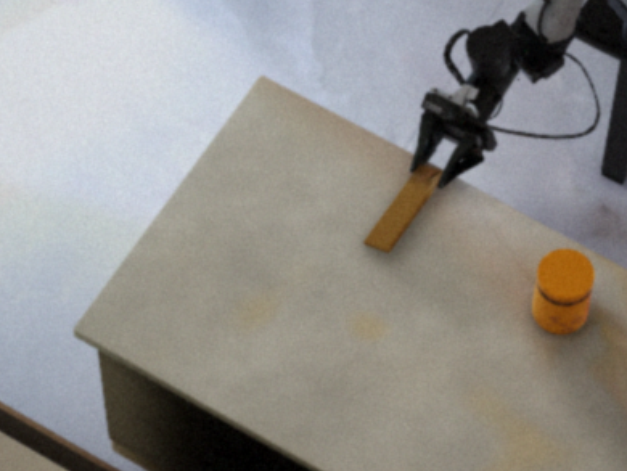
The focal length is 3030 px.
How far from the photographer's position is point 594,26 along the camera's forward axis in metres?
4.46

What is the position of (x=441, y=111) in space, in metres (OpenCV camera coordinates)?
(0.174, -0.169, 4.124)

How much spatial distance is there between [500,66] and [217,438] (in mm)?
644

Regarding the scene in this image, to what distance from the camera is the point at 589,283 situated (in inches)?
158.21

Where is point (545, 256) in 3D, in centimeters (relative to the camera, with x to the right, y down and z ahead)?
(31.0, 2.8, 403.8)

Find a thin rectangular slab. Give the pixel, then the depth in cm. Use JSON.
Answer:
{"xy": [430, 180], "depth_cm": 418.1}

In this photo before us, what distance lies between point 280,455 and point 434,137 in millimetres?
498

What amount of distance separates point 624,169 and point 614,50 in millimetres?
333

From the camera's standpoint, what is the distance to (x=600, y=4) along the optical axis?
4.48 metres

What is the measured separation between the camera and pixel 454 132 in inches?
166.09

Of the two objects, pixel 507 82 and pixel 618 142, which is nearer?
pixel 507 82

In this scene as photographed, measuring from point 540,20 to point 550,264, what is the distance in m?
0.36

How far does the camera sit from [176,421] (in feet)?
13.86

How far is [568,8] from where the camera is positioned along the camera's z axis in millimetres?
4163

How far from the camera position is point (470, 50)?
4.15 m

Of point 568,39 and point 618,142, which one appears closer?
point 568,39

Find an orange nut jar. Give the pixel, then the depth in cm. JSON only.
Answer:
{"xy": [568, 315], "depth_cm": 405.2}

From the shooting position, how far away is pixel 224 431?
4151mm
